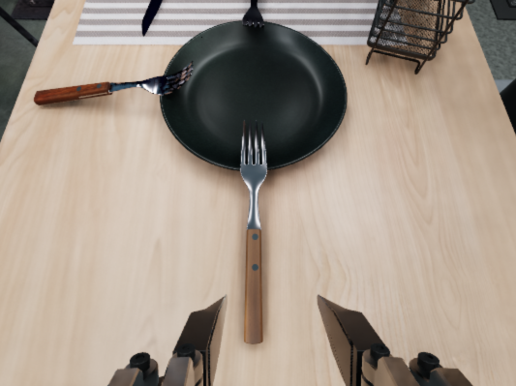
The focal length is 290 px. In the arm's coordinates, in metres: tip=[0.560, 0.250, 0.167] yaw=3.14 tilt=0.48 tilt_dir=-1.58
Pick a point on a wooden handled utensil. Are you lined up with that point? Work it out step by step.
Wooden handled utensil: pixel (255, 293)
Where the gripper would land: (265, 305)
Gap right in the picture ≈ -0.010 m
Gap up in the picture ≈ 0.009 m
Picture right, in the arm's axes = (cos(yaw), sin(yaw)) = (cos(3.14), sin(3.14)) = (-1.000, 0.002)
Picture up, in the arm's axes = (-sin(yaw), cos(yaw)) = (-0.002, -1.000)
Move = gap right × picture right + gap up × picture up = -0.010 × (-1.000, 0.002) + 0.009 × (-0.002, -1.000) = (0.010, -0.009) m
Target = tip + move = (0.560, 0.250) + (0.010, -0.009) = (0.570, 0.241) m
Length of the move = √(0.010² + (-0.009)²) = 0.013 m
Lined up (within 0.02 m)? 0.013 < 0.02, so yes
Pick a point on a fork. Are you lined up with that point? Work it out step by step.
Fork: pixel (55, 97)
Where the gripper would land: (265, 305)
Gap right in the picture ≈ -0.243 m
Gap up in the picture ≈ 0.227 m
Picture right, in the arm's axes = (cos(yaw), sin(yaw)) = (cos(3.14), sin(3.14)) = (-1.000, 0.002)
Picture up, in the arm's axes = (-sin(yaw), cos(yaw)) = (-0.002, -1.000)
Move = gap right × picture right + gap up × picture up = -0.243 × (-1.000, 0.002) + 0.227 × (-0.002, -1.000) = (0.243, -0.227) m
Target = tip + move = (0.560, 0.250) + (0.243, -0.227) = (0.803, 0.023) m
Length of the move = √(0.243² + (-0.227)²) = 0.333 m
Lined up (within 0.02 m)? 0.333 ≥ 0.02, so no
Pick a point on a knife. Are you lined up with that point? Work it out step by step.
Knife: pixel (151, 15)
Where the gripper would land: (265, 305)
Gap right in the picture ≈ -0.156 m
Gap up in the picture ≈ 0.378 m
Picture right, in the arm's axes = (cos(yaw), sin(yaw)) = (cos(3.14), sin(3.14)) = (-1.000, 0.002)
Picture up, in the arm's axes = (-sin(yaw), cos(yaw)) = (-0.002, -1.000)
Move = gap right × picture right + gap up × picture up = -0.156 × (-1.000, 0.002) + 0.378 × (-0.002, -1.000) = (0.155, -0.378) m
Target = tip + move = (0.560, 0.250) + (0.155, -0.378) = (0.715, -0.128) m
Length of the move = √(0.155² + (-0.378)²) = 0.409 m
Lined up (within 0.02 m)? 0.409 ≥ 0.02, so no
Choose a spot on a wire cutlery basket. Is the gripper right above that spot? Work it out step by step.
Wire cutlery basket: pixel (447, 16)
Where the gripper would land: (265, 305)
Gap right in the picture ≈ 0.190 m
Gap up in the picture ≈ 0.277 m
Picture right, in the arm's axes = (cos(yaw), sin(yaw)) = (cos(3.14), sin(3.14)) = (-1.000, 0.002)
Picture up, in the arm's axes = (-sin(yaw), cos(yaw)) = (-0.002, -1.000)
Move = gap right × picture right + gap up × picture up = 0.190 × (-1.000, 0.002) + 0.277 × (-0.002, -1.000) = (-0.191, -0.277) m
Target = tip + move = (0.560, 0.250) + (-0.191, -0.277) = (0.369, -0.027) m
Length of the move = √((-0.191)² + (-0.277)²) = 0.336 m
Lined up (within 0.02 m)? 0.336 ≥ 0.02, so no
